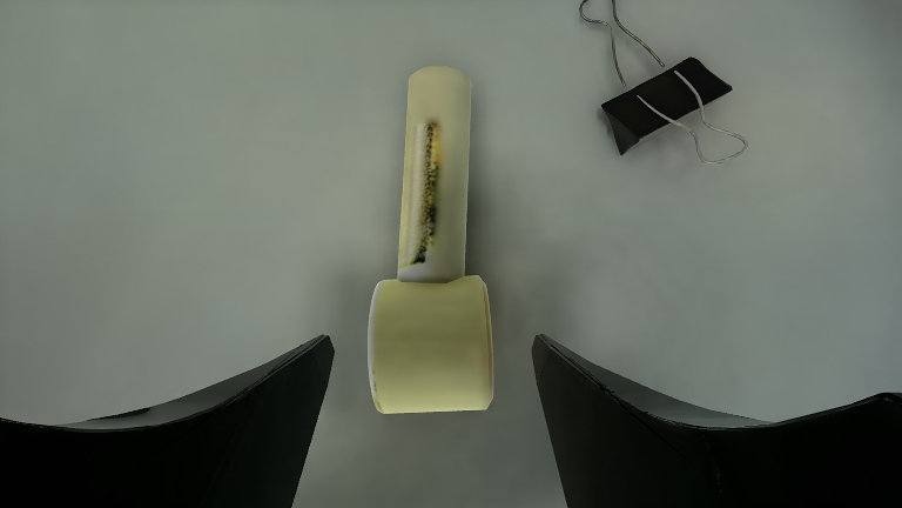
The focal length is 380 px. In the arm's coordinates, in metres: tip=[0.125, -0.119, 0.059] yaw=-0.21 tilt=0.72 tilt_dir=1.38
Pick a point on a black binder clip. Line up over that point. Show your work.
Black binder clip: at (675, 101)
Spot straight below the gripper: (432, 326)
Error right in the picture: about 0.114 m
Error up in the picture: about 0.101 m
Picture right, in the arm's axes = (cos(yaw), sin(yaw)) = (cos(-0.21), sin(-0.21)) = (0.978, -0.208)
Picture up, in the arm's axes = (-sin(yaw), cos(yaw)) = (0.208, 0.978)
Move = error right * picture right + error up * picture up = 0.114 * (0.978, -0.208) + 0.101 * (0.208, 0.978) = (0.133, 0.075) m
Goal = tip + move = (0.125, -0.119) + (0.133, 0.075) = (0.258, -0.044) m
Distance to move = sqrt(0.133^2 + 0.075^2) = 0.153 m
Lined up already (within 0.02 m)? 0.153 >= 0.02, so no
